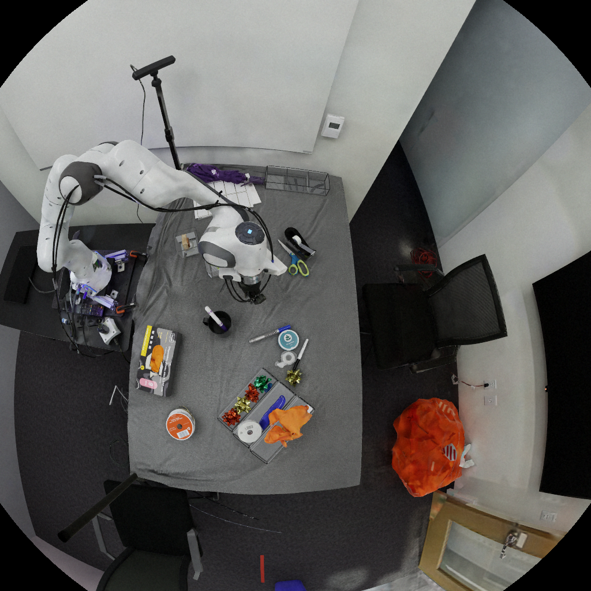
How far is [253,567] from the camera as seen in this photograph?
40.05 inches

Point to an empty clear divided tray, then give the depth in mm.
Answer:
[303,182], 1221 mm

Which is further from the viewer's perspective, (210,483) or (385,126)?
(385,126)

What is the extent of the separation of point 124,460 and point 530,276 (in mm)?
2951

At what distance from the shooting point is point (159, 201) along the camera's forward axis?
0.470 metres

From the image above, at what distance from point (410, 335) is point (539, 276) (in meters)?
0.957

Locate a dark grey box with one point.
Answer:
[149,378]

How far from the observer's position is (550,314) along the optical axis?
32.70 inches

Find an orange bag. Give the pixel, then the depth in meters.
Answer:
[444,451], 1.197 meters

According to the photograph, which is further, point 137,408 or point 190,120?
point 190,120

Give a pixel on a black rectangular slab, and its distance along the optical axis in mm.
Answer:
[30,262], 790 mm

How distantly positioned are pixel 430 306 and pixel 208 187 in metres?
1.424

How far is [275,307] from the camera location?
3.188ft

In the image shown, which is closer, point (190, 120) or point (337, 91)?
point (337, 91)

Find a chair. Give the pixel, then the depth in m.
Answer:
[394,329], 1.310 m

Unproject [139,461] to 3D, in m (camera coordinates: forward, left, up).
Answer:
(0.674, 0.598, -0.638)

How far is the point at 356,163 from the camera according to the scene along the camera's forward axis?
1177mm

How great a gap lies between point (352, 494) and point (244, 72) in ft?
8.135

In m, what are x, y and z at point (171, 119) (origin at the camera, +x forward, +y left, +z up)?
(0.872, 0.591, 0.835)

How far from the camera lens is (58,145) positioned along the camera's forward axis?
780 millimetres

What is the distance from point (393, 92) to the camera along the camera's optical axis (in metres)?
0.753

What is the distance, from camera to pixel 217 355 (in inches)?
34.45
